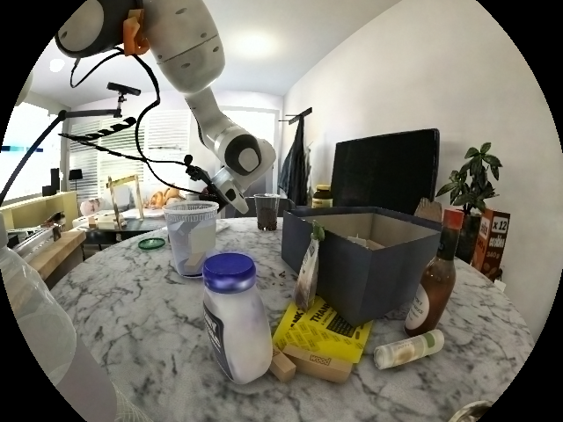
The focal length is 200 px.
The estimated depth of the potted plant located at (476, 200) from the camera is 16.5 inches.
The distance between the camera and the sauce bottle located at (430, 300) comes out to 6.8 inches.
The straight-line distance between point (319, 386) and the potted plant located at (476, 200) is 27.0 inches.
